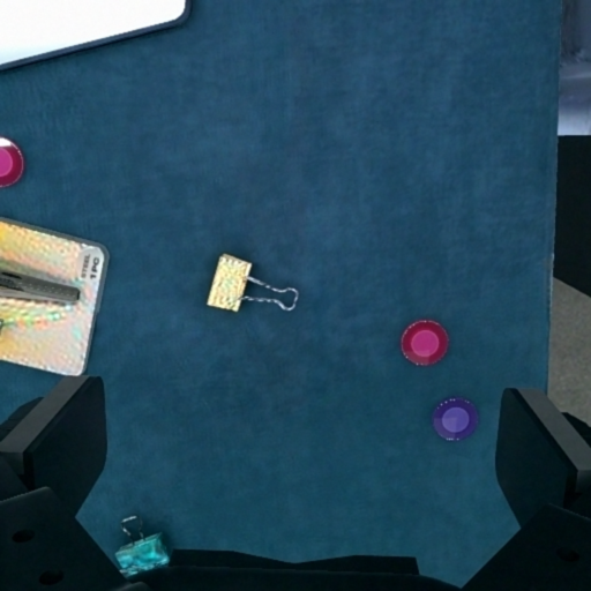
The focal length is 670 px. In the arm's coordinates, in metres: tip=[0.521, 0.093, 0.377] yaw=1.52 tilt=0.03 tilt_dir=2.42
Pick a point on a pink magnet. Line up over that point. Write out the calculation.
Pink magnet: pixel (424, 337)
Going straight down, the gripper lands at: (300, 234)
Error right in the image ≈ 0.082 m
Error up in the image ≈ -0.064 m
Image right, in the arm's axes = (cos(yaw), sin(yaw)) = (cos(1.52), sin(1.52)) = (0.051, 0.999)
Image up, in the arm's axes = (-sin(yaw), cos(yaw)) = (-0.999, 0.051)
Move = error right · image right + error up · image up = 0.082 · (0.051, 0.999) + (-0.064) · (-0.999, 0.051) = (0.068, 0.079) m
Target = tip + move = (0.521, 0.093) + (0.068, 0.079) = (0.589, 0.172) m
Length of the move = √(0.068² + 0.079²) = 0.104 m
Already lined up (within 0.02 m)? 0.104 ≥ 0.02, so no
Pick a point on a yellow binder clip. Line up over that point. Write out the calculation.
Yellow binder clip: pixel (222, 297)
Going straight down, the gripper lands at: (300, 234)
Error right in the image ≈ -0.048 m
Error up in the image ≈ -0.038 m
Image right, in the arm's axes = (cos(yaw), sin(yaw)) = (cos(1.52), sin(1.52)) = (0.051, 0.999)
Image up, in the arm's axes = (-sin(yaw), cos(yaw)) = (-0.999, 0.051)
Move = error right · image right + error up · image up = -0.048 · (0.051, 0.999) + (-0.038) · (-0.999, 0.051) = (0.036, -0.050) m
Target = tip + move = (0.521, 0.093) + (0.036, -0.050) = (0.557, 0.043) m
Length of the move = √(0.036² + (-0.050)²) = 0.062 m
Already lined up (within 0.02 m)? 0.062 ≥ 0.02, so no
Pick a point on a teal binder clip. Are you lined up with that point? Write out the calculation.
Teal binder clip: pixel (151, 555)
Going straight down, the gripper lands at: (300, 234)
Error right in the image ≈ -0.098 m
Error up in the image ≈ -0.225 m
Image right, in the arm's axes = (cos(yaw), sin(yaw)) = (cos(1.52), sin(1.52)) = (0.051, 0.999)
Image up, in the arm's axes = (-sin(yaw), cos(yaw)) = (-0.999, 0.051)
Move = error right · image right + error up · image up = -0.098 · (0.051, 0.999) + (-0.225) · (-0.999, 0.051) = (0.220, -0.109) m
Target = tip + move = (0.521, 0.093) + (0.220, -0.109) = (0.741, -0.016) m
Length of the move = √(0.220² + (-0.109)²) = 0.246 m
Lined up (within 0.02 m)? 0.246 ≥ 0.02, so no
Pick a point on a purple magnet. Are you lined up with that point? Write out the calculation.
Purple magnet: pixel (451, 410)
Going straight down, the gripper lands at: (300, 234)
Error right in the image ≈ 0.104 m
Error up in the image ≈ -0.114 m
Image right, in the arm's axes = (cos(yaw), sin(yaw)) = (cos(1.52), sin(1.52)) = (0.051, 0.999)
Image up, in the arm's axes = (-sin(yaw), cos(yaw)) = (-0.999, 0.051)
Move = error right · image right + error up · image up = 0.104 · (0.051, 0.999) + (-0.114) · (-0.999, 0.051) = (0.119, 0.098) m
Target = tip + move = (0.521, 0.093) + (0.119, 0.098) = (0.640, 0.191) m
Length of the move = √(0.119² + 0.098²) = 0.154 m
Lined up (within 0.02 m)? 0.154 ≥ 0.02, so no
